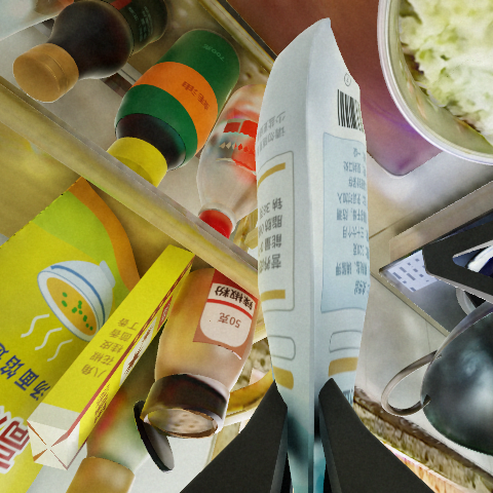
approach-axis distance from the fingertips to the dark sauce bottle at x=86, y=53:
277 mm.
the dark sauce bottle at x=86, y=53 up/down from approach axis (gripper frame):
Up 92 mm.
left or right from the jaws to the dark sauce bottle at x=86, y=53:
Left.
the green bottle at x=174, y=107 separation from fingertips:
298 mm.
